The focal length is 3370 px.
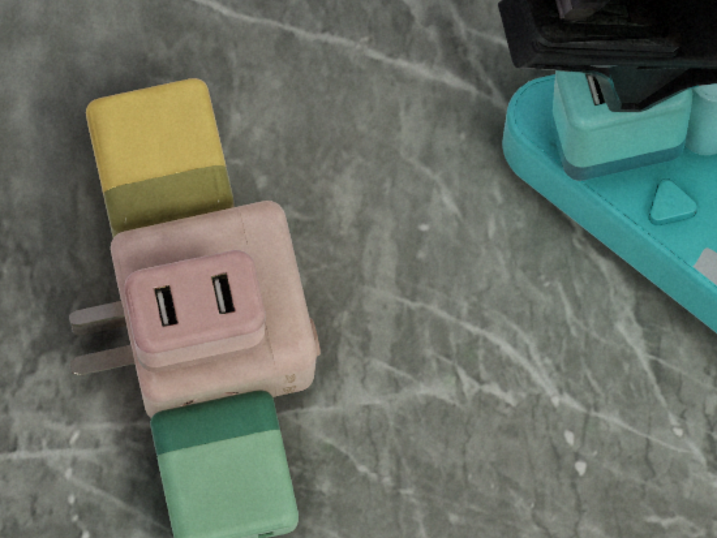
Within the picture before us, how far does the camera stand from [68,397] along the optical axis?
3.730 ft

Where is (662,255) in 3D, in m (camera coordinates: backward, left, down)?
(-1.111, -0.100, -0.004)

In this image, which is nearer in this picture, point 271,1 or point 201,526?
point 201,526

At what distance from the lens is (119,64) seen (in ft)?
3.807

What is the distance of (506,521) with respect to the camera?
1.133 m

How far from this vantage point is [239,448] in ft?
3.608

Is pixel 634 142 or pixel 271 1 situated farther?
pixel 271 1

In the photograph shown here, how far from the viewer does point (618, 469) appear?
1.138 metres

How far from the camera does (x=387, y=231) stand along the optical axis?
3.779 feet

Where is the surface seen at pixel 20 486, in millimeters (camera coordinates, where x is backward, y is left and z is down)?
(-1130, 114, 73)

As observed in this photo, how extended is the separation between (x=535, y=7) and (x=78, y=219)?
0.862 feet

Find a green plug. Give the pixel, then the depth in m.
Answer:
(226,506), 1.096 m

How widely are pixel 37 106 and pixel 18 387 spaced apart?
3.86 inches

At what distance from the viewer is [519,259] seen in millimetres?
1151

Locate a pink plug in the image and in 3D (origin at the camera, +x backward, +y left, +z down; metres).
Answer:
(192, 306), at (-1.038, 0.051, 0.012)

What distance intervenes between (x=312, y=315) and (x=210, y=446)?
7.0 centimetres

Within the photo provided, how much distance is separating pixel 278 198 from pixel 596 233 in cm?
10.9

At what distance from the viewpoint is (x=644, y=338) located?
1.147 meters
